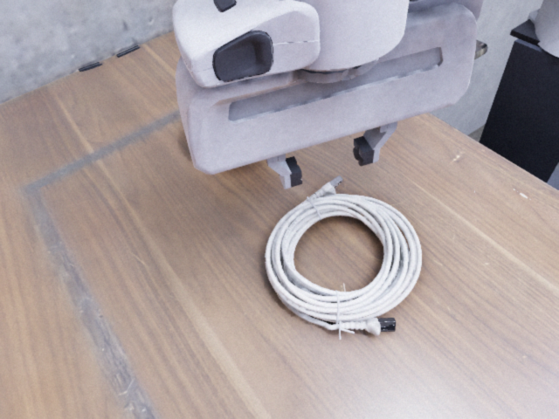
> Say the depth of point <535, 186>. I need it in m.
Roughly 0.48 m from the viewpoint.
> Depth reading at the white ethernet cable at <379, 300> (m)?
It's roughly 0.39 m from the lens.
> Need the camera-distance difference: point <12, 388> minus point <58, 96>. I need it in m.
Just about -0.29 m.
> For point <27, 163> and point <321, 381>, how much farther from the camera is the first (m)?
About 0.22 m further away.
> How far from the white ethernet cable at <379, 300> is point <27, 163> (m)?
That's roughly 0.50 m.
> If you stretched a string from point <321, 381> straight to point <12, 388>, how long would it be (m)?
I'd say 0.28 m.
